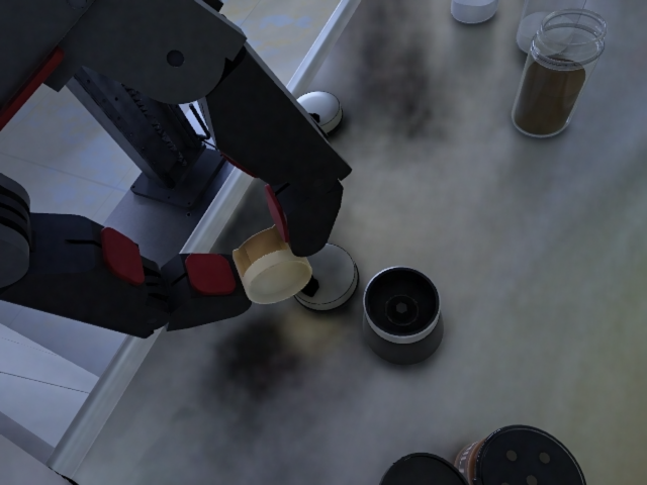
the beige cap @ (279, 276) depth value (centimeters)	27.5
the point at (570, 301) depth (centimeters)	29.4
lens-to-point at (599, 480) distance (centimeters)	24.0
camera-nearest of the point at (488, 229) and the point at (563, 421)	point at (563, 421)
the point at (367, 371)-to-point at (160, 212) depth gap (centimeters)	63.6
